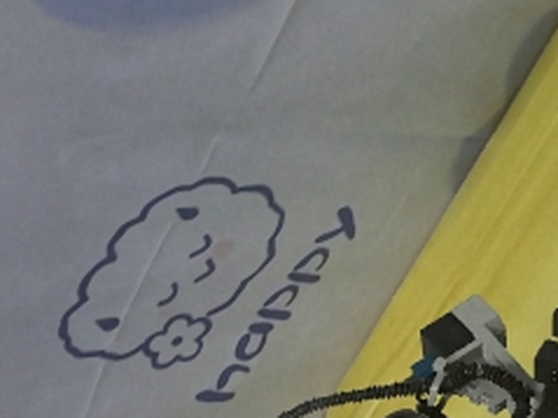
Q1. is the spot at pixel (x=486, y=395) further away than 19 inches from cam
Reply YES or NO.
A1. YES

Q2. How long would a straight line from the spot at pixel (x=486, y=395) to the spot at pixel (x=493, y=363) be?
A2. 0.8 inches

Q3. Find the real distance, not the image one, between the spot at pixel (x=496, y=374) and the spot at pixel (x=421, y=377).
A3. 2.2 inches

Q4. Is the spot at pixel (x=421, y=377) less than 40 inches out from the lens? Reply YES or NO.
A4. YES

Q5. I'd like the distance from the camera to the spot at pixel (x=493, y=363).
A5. 26.0 inches

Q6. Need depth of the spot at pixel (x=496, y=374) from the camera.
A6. 24.7 inches

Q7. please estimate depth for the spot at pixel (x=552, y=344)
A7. 24.2 inches

